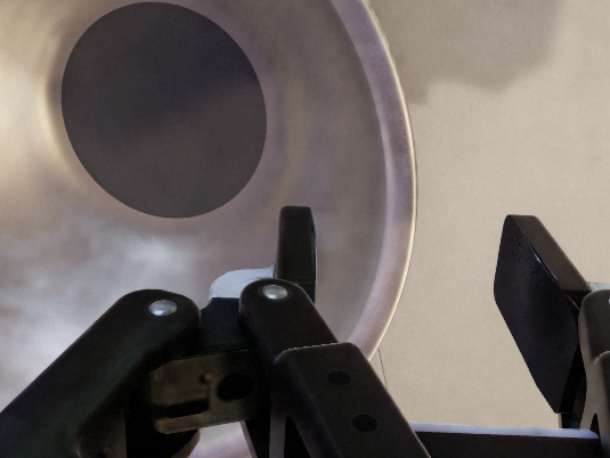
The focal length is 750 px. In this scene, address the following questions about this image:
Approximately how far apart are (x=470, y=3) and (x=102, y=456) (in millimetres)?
183

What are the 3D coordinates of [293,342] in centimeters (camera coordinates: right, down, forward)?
(-0.2, 1.7, 11.0)

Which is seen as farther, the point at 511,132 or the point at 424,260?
the point at 424,260

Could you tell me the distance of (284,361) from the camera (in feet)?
0.329

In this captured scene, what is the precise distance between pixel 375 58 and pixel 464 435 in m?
0.096

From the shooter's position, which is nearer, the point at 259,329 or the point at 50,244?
the point at 259,329

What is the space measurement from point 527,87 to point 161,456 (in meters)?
0.171

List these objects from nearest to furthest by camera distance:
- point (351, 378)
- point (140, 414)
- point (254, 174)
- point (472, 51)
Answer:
1. point (351, 378)
2. point (140, 414)
3. point (472, 51)
4. point (254, 174)

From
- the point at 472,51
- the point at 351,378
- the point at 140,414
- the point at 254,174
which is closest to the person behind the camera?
the point at 351,378

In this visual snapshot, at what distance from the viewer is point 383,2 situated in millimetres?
237

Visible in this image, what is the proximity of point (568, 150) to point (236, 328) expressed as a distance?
0.520 feet

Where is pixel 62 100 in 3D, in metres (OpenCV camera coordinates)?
(-0.091, -0.048, 0.274)

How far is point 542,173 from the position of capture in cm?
24.8

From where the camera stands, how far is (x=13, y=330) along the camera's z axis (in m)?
0.268

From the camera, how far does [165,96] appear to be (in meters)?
0.264

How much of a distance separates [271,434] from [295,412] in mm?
15

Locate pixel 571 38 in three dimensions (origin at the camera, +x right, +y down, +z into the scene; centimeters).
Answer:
(8.2, -5.9, 22.9)

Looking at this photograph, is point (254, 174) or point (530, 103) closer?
point (530, 103)

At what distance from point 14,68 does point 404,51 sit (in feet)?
0.456

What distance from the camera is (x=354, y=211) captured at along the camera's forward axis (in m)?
0.232

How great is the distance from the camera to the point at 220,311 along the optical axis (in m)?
0.129

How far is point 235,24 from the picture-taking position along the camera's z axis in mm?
248

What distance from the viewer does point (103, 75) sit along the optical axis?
26.7 cm
